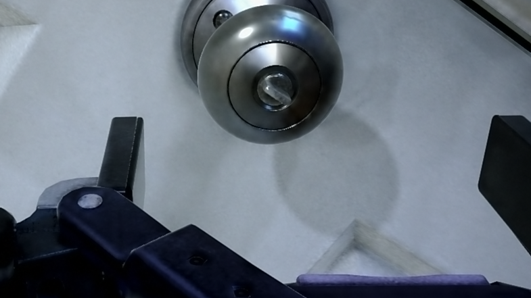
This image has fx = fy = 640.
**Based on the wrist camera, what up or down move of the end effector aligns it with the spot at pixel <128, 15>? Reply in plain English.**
You need 0.4 centimetres up.

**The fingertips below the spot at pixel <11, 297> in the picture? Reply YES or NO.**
NO.

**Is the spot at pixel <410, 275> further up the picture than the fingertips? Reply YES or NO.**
NO.

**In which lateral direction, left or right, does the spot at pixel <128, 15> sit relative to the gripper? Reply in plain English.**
It's left for the spot at pixel <128, 15>.

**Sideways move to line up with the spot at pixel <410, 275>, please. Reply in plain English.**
About 8.9 centimetres right.

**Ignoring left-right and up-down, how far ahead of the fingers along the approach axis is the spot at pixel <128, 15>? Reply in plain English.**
Roughly 11.4 centimetres ahead of the tips.

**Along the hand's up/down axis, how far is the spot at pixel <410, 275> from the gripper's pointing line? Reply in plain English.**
A correction of 13.9 centimetres down.

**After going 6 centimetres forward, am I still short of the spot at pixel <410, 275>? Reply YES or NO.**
YES

